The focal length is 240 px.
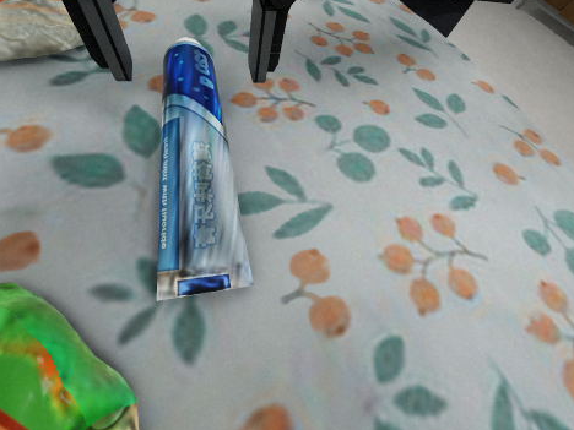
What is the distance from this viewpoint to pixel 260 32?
11.4 centimetres

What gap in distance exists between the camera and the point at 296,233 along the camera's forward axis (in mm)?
155

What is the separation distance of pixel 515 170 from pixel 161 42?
350 mm

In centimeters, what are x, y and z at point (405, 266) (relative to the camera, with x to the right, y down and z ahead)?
(7.8, 3.5, 16.2)

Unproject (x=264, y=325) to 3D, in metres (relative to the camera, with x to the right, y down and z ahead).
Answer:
(-0.013, 0.060, 0.126)

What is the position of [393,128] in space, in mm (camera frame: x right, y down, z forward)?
(97, -80, 225)

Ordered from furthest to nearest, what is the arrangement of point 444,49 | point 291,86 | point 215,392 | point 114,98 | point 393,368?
point 444,49, point 291,86, point 114,98, point 393,368, point 215,392

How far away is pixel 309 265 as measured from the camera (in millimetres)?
147

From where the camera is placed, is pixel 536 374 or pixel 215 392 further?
pixel 536 374

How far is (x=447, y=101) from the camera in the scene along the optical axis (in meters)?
0.265

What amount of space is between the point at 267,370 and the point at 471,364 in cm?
11.9

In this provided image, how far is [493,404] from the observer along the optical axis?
13.6 centimetres

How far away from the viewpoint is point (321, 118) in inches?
8.28

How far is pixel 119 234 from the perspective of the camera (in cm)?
12.9

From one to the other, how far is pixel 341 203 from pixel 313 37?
21.4 cm

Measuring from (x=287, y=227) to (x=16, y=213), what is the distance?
0.506 feet

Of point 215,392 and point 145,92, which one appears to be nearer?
point 215,392

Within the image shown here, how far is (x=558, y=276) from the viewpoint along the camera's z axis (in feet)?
0.616

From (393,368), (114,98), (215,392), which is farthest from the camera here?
(114,98)

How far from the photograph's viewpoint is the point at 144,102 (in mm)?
175

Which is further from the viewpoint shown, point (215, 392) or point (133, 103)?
point (133, 103)

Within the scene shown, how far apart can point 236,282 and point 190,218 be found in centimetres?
4.1

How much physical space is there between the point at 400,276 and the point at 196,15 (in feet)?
1.019
